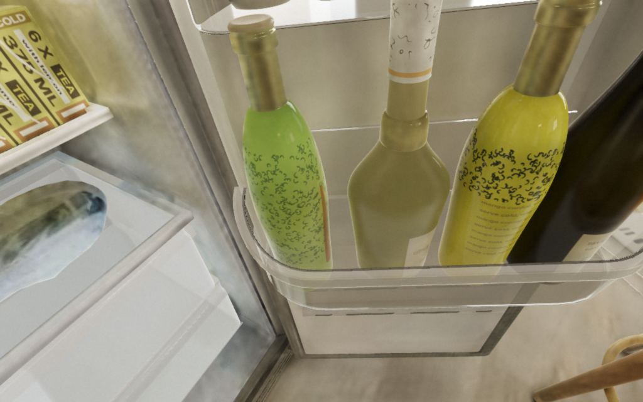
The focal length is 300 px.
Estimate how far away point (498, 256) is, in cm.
28.7
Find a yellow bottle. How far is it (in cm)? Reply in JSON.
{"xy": [525, 138], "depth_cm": 20.5}
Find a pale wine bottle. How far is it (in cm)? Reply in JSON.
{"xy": [414, 176], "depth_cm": 23.6}
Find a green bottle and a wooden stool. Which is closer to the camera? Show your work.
Green bottle: at (280, 185), depth ≈ 22.9 cm
Wooden stool: at (611, 374), depth ≈ 58.9 cm
Depths: 22.9 < 58.9
Closer to the camera: green bottle
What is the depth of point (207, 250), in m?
0.659
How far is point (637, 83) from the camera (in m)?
0.197
